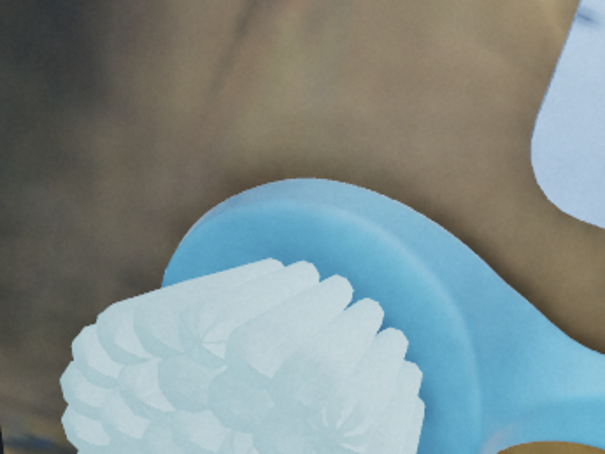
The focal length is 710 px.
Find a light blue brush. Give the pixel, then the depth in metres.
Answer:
(353,340), 0.061 metres

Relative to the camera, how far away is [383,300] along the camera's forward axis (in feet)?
0.23

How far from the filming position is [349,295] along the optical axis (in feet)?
0.23

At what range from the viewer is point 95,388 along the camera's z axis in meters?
0.07

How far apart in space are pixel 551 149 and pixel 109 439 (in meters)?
0.05

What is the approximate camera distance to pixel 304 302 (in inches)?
2.46

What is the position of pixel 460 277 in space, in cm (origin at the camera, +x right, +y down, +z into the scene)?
(1.6, 0.5, 7.0)

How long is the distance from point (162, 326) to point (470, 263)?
3.1cm

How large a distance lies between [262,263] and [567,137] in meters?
0.03

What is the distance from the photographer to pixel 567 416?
8.1 centimetres

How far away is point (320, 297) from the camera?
0.06 m

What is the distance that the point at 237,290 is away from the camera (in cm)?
6.2

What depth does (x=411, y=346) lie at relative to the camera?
69mm

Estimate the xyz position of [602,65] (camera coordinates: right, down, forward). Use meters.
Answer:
(0.030, -0.016, 0.068)
